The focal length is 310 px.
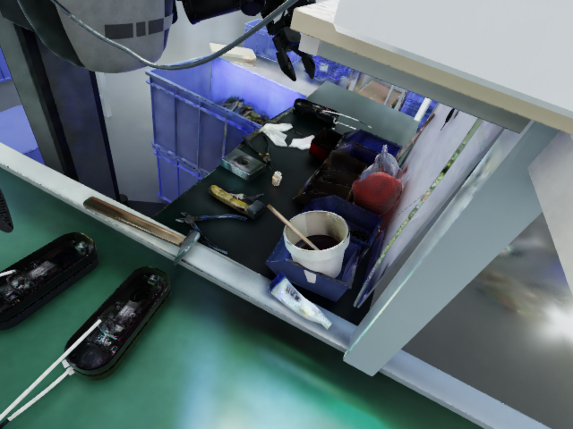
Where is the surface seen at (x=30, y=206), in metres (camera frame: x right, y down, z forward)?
(-0.540, -0.018, 0.670)

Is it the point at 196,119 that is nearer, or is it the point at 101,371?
the point at 101,371

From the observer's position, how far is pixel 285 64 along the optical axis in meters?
0.941

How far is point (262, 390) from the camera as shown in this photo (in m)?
0.509

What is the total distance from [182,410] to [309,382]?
20.5 cm

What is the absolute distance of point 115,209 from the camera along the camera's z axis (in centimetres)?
66.8

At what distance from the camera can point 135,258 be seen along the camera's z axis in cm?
63.3

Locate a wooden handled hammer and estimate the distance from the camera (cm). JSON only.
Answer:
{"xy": [139, 222], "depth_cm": 65.8}

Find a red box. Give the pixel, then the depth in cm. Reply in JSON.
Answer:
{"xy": [322, 153], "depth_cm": 102.5}

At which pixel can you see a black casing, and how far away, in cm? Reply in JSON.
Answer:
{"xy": [113, 322], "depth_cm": 50.5}

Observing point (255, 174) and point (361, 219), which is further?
point (255, 174)

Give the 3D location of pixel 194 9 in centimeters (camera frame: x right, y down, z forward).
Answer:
(-26.3, -59.1, 90.3)

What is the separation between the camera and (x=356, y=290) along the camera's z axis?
692 mm

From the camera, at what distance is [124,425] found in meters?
0.441

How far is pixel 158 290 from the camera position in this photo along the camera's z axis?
0.562 metres

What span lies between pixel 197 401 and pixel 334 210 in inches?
20.17

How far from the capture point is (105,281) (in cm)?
58.5

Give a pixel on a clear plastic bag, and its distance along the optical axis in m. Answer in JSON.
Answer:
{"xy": [385, 164], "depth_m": 0.761}

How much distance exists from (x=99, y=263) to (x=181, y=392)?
0.297 metres

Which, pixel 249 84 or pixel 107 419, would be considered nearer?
pixel 107 419

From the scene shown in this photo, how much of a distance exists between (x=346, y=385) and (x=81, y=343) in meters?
0.432
